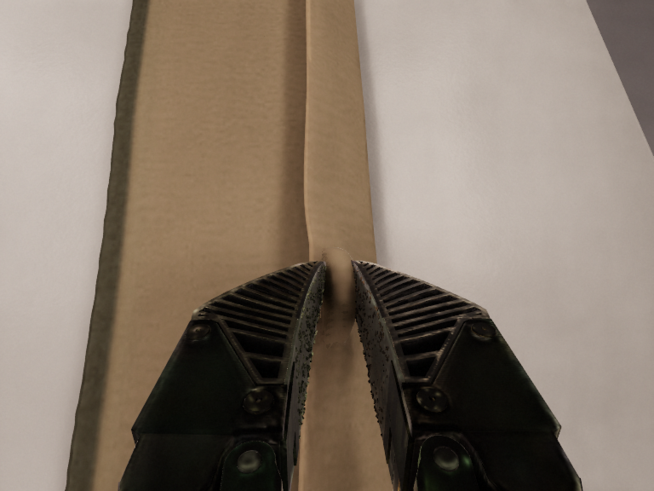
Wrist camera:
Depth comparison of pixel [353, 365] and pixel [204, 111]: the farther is pixel [204, 111].
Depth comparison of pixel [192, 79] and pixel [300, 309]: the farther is pixel [192, 79].
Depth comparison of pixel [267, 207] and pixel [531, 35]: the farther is pixel [531, 35].
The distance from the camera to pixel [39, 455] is 0.149 metres.
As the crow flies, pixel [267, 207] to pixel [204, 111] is 0.067 metres.
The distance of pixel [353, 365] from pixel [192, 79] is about 0.176 metres.
